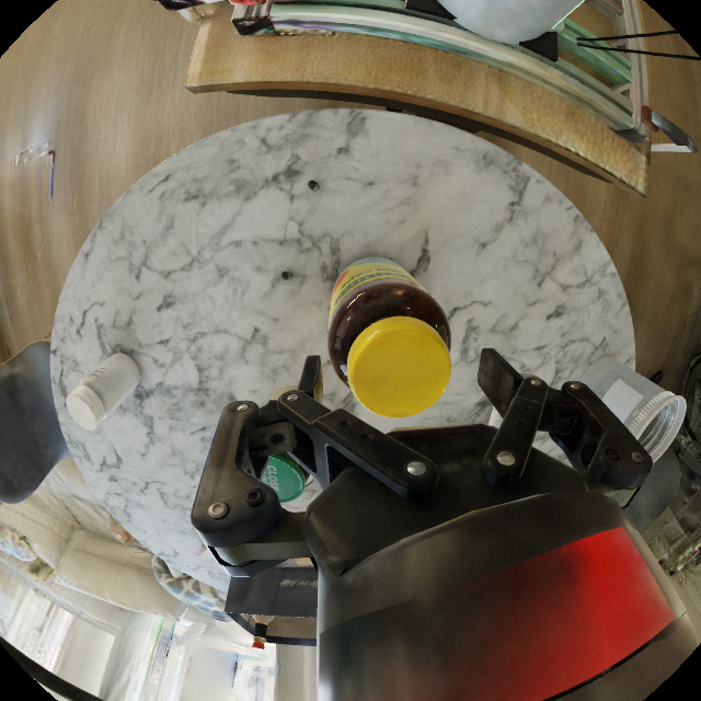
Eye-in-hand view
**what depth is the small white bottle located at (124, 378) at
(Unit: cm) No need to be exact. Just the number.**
30

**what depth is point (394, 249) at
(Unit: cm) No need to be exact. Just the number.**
29

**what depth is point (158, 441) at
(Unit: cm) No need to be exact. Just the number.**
38

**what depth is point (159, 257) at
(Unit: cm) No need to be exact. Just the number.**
28

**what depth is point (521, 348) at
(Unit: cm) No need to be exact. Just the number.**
33

